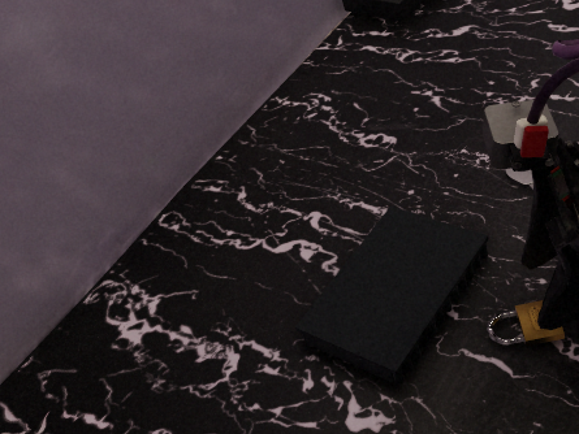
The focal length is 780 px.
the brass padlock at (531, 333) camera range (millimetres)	624
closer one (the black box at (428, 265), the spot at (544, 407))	spot at (544, 407)
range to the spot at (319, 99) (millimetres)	954
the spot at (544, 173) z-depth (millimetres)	571
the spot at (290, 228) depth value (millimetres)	805
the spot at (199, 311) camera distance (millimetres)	757
